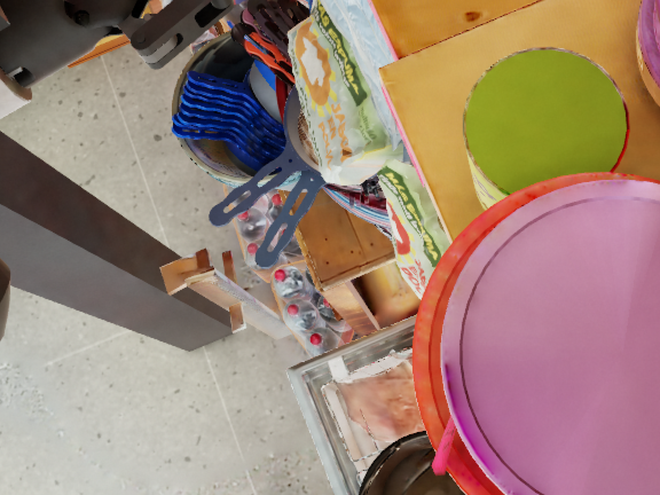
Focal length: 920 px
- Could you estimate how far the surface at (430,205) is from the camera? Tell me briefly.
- Approximately 28.0 in.
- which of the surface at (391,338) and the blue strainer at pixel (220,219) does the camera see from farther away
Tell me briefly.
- The surface at (391,338), I'd say.
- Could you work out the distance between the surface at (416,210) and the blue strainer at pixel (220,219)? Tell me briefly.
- Best guess: 14.8 in.
